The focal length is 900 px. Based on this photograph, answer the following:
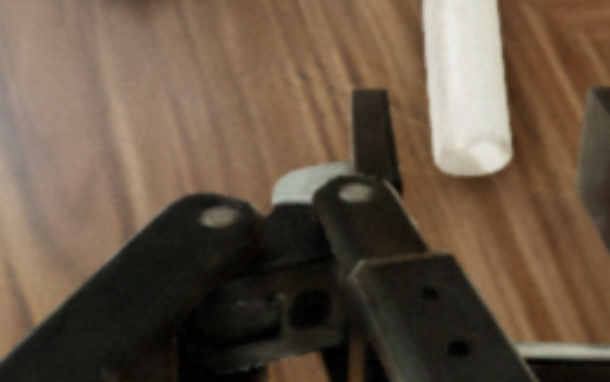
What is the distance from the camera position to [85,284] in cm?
10.5

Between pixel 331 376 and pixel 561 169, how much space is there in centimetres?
10.3

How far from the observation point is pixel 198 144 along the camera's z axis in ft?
0.70

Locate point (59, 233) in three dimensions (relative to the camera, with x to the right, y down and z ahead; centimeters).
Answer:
(-5.5, 0.9, 20.5)

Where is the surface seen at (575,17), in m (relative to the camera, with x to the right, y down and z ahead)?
(0.068, -0.044, 0.224)

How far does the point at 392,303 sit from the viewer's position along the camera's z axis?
94mm

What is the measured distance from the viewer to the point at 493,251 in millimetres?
199

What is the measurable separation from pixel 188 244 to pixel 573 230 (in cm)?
11.5

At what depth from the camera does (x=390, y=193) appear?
12.2cm

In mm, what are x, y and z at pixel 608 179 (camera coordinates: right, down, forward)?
(51, -2, 151)

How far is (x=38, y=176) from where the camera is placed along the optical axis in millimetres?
211

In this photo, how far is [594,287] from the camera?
19.4cm

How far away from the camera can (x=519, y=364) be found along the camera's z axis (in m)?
0.09

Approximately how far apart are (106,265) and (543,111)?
135 millimetres

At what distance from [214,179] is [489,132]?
63mm

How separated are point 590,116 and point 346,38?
0.259 ft

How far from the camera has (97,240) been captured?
0.667ft

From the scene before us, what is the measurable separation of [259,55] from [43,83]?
0.05m
